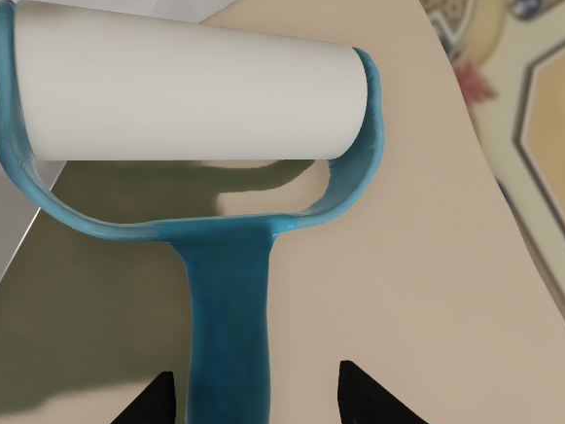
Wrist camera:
- How far off is the blue lint roller at column 199, row 72 from whoever took this picture? In cm, please.
- about 9.4 centimetres
- Tell me how far into the scene the spot at column 230, row 53 sits, measured from the camera. In cm, please.
- about 9.9 centimetres
- Where along the depth axis is the spot at column 199, row 396, counting from the camera? In cm, please.
- about 10.1 centimetres
- How long would a straight line from the spot at column 326, row 192 to the blue lint roller at column 199, row 72 be? In cm, please.
- about 6.1 centimetres
- distance from camera to the spot at column 351, row 96? In cm, please.
- about 11.6 centimetres
- What's the depth of the spot at column 118, row 422 in this frame? In cm, please.
- about 7.4 centimetres
- What's the camera's distance to the spot at column 326, row 192? In cm, please.
- about 13.4 centimetres
